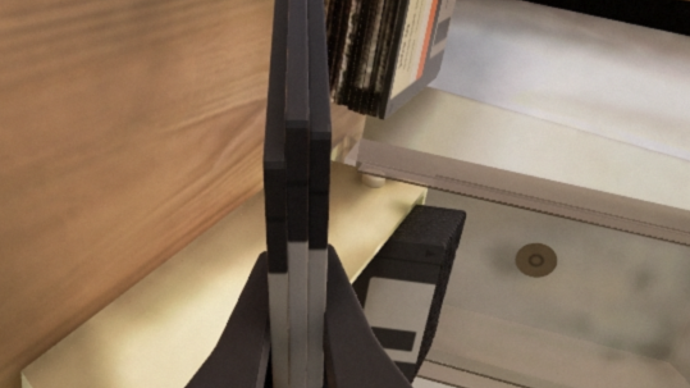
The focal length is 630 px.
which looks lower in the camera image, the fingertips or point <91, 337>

In the camera image, point <91, 337> appears lower than the fingertips.

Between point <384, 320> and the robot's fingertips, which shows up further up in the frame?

The robot's fingertips are further up in the frame.

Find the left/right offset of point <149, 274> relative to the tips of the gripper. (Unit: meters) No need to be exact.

About 0.06 m left.

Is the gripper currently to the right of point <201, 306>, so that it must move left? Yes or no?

Yes

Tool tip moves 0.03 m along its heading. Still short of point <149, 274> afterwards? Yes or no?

Yes

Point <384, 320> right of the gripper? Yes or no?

Yes

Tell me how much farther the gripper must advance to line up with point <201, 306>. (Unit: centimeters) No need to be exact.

Still 6 cm.

